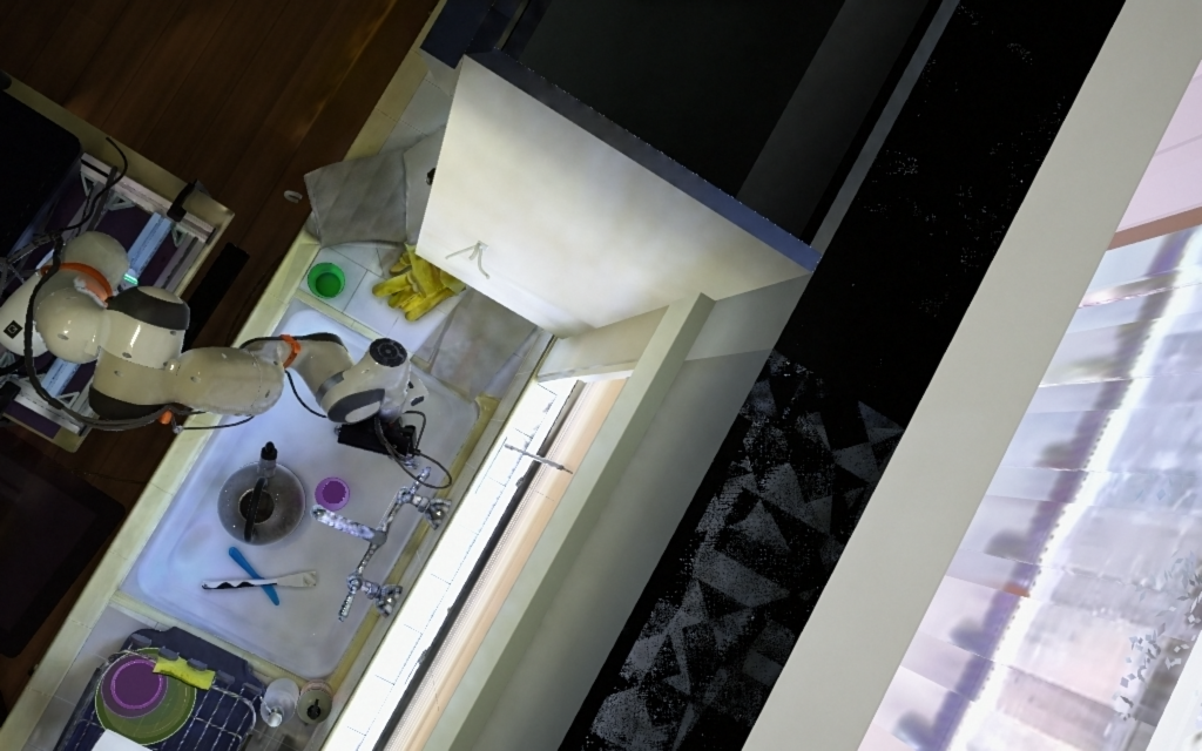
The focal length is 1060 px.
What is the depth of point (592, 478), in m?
1.16
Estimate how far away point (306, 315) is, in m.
2.34
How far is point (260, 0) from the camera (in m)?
3.19
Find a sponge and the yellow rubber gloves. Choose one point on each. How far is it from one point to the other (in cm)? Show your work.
Sponge: at (194, 678), depth ~ 207.3 cm
Yellow rubber gloves: at (427, 296), depth ~ 232.2 cm
Difference across the image ~ 87.6 cm
Depth difference = 232.2 - 207.3 = 24.9 cm
Total distance = sqrt(difference across the image**2 + depth difference**2) = sqrt(87.6**2 + 24.9**2) = 91.1 cm
